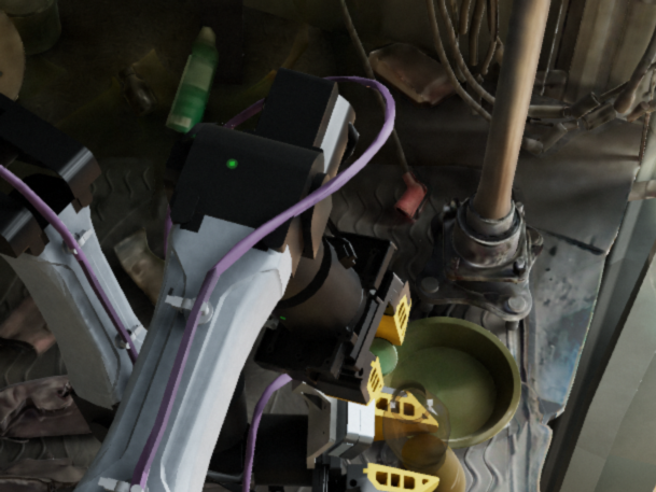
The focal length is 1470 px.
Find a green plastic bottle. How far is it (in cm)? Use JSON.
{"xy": [196, 92], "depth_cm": 144.0}
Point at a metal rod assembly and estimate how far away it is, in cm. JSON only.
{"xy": [479, 256], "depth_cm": 130.8}
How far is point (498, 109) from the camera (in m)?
1.185
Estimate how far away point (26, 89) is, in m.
1.481
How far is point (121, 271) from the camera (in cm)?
136.4
